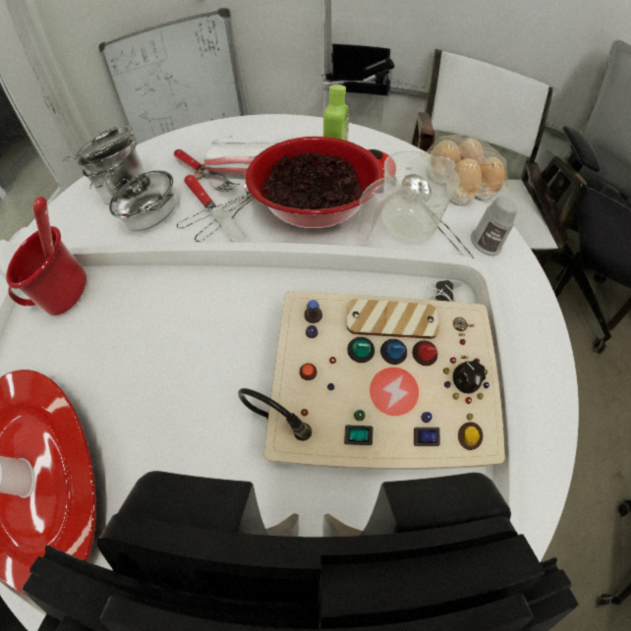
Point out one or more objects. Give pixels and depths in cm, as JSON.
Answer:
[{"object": "desk chair", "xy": [621, 508], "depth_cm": 69.2}, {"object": "clear measuring cup", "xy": [408, 204], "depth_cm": 30.7}, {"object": "office chair", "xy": [607, 229], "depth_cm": 79.6}, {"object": "wooden button board", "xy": [372, 403], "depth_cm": 24.0}]

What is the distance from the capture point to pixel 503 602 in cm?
2.1

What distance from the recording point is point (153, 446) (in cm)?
24.9

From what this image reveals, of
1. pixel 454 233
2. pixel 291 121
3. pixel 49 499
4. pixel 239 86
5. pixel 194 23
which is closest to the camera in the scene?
pixel 49 499

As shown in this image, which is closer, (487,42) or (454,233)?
(454,233)

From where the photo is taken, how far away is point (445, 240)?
36.9cm

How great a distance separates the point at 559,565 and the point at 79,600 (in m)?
1.392

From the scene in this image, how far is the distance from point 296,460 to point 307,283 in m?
0.180

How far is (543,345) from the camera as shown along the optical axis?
0.297 metres

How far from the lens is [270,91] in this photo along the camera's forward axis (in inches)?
41.60

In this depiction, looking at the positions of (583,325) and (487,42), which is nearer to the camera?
(487,42)

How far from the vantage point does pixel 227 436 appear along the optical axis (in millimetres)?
255

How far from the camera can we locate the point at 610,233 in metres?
0.788

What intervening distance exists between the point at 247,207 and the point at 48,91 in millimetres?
1538

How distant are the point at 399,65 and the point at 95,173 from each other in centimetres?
106.2

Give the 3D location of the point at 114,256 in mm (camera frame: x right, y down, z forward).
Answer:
(-247, -75, 339)

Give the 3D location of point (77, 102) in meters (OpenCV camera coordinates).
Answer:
(-1.155, -1.059, 1.023)

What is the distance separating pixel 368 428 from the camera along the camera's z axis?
0.228 metres
